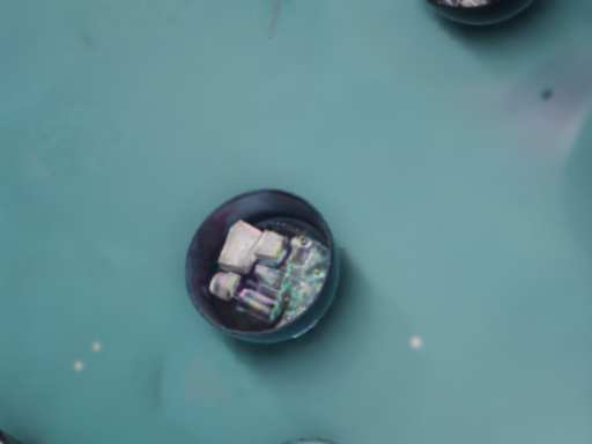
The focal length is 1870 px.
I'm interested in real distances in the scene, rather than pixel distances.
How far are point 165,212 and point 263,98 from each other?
6.4 centimetres

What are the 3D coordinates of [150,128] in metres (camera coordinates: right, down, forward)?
(-0.063, -0.040, 0.813)

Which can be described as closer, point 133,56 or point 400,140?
point 400,140

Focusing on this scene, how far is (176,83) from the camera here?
81.7 cm

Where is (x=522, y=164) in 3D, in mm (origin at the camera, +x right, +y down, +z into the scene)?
(91, -23, 750)

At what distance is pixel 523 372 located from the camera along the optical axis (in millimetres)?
718

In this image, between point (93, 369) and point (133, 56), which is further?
point (133, 56)

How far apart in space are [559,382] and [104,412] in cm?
18.8

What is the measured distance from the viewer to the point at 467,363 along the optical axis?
2.383ft

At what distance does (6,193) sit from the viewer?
0.824m

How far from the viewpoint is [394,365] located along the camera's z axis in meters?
0.736

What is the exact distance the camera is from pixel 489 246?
74.2 centimetres

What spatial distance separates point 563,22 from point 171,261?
0.625 feet

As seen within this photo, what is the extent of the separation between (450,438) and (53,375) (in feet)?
0.572

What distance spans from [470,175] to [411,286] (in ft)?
0.170

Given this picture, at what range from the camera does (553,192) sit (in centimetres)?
74.2

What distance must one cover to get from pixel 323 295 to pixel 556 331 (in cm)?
9.1

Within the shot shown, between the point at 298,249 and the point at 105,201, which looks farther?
the point at 105,201

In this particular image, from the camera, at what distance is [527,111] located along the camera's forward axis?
75.8cm

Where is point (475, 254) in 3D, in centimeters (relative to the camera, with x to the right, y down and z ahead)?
(7.1, 1.3, 74.2)

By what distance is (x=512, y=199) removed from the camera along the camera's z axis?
29.37 inches
